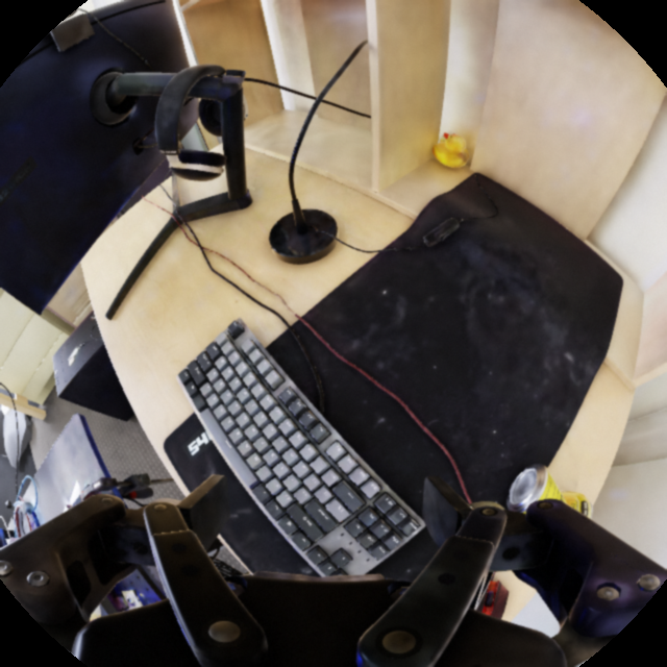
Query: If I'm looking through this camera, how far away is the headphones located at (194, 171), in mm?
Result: 380
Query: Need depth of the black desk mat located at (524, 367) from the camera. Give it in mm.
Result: 338
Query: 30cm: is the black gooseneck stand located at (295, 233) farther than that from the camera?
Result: Yes.
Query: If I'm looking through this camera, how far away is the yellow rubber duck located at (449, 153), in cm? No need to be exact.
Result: 49
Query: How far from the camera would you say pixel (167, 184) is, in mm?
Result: 659
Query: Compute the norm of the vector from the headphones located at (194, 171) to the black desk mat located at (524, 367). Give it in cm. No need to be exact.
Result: 59
